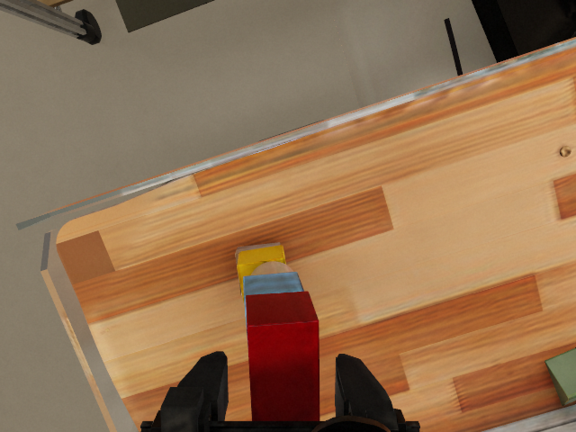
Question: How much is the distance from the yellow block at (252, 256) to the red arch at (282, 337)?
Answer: ~104 mm

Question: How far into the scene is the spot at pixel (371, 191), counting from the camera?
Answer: ~316 mm

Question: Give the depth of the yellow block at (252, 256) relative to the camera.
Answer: ~293 mm

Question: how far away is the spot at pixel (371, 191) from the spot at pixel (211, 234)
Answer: ~112 mm

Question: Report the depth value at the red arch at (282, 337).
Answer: ~194 mm

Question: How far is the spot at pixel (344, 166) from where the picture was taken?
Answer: ~313 mm

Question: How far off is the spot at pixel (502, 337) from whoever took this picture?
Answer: ~339 mm

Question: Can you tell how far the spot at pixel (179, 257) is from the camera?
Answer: ~326 mm

